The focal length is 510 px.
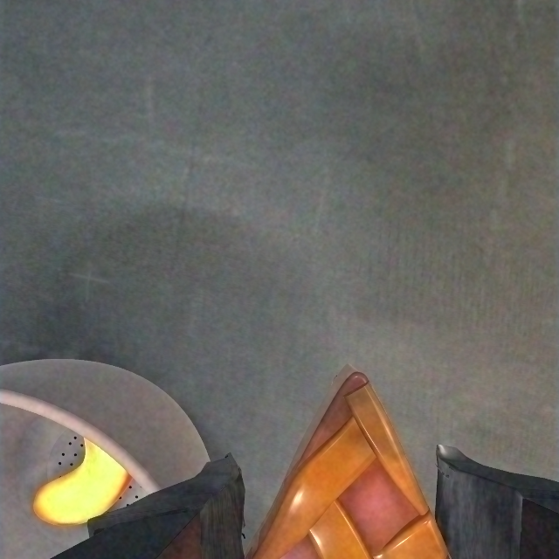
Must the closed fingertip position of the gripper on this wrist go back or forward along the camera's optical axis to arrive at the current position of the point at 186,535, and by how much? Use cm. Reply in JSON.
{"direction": "back", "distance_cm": 3.3}

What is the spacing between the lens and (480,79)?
0.739ft

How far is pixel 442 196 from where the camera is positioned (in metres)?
0.226

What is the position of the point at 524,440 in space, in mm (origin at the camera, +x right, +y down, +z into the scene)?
(111, 73, 228)

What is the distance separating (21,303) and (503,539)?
0.711ft

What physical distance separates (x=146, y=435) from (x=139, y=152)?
13.6 cm

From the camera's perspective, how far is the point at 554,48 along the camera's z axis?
0.738ft

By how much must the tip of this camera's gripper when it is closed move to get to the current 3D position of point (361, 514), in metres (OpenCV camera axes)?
(0.003, -0.003, -0.011)

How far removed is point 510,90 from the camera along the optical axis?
22.5cm

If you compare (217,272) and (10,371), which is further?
(217,272)

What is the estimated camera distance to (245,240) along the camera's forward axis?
22.6cm

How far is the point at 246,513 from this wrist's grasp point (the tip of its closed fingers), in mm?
152

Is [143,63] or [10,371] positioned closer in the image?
[10,371]

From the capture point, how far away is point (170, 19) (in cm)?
22.4

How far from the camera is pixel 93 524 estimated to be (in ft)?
0.201

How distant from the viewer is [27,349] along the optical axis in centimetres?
22.7

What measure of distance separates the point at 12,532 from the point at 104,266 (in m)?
0.119

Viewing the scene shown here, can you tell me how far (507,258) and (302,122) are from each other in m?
0.110

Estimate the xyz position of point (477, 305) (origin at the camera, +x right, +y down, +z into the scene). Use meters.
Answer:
(0.089, 0.012, 0.227)

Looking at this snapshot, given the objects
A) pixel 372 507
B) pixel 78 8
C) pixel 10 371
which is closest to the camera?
pixel 372 507

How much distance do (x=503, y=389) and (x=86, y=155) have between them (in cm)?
21.5

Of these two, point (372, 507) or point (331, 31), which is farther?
point (331, 31)

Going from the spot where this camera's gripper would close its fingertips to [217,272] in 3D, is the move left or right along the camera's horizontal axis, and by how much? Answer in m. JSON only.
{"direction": "left", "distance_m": 0.038}

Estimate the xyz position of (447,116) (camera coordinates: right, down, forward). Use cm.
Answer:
(7.5, -7.3, 22.5)

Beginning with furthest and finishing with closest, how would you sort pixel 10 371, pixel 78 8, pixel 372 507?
pixel 78 8 > pixel 10 371 > pixel 372 507

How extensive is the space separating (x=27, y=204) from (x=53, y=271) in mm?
32

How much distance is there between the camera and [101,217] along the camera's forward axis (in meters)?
0.226
